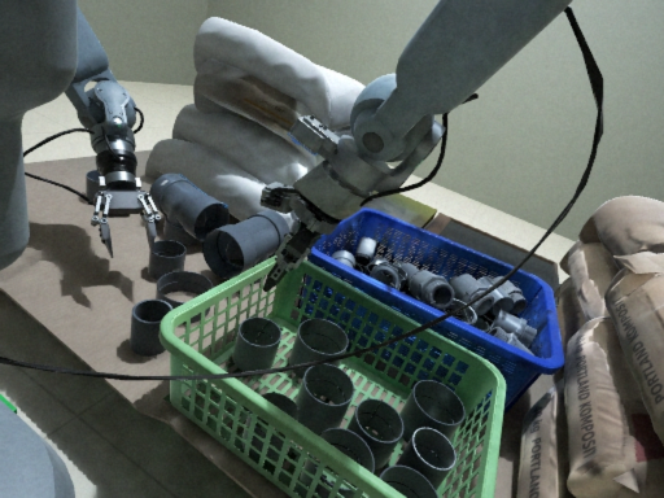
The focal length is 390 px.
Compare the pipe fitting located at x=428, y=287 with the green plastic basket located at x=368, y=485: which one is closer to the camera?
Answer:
the green plastic basket
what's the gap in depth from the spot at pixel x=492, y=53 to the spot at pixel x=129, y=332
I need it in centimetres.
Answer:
36.3 cm
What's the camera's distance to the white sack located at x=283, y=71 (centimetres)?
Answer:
95.9 cm
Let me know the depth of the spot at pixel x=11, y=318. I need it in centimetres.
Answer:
80.1 cm
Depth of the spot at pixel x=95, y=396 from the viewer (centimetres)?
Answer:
70.7 cm
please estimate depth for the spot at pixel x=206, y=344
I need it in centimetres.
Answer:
69.3 cm
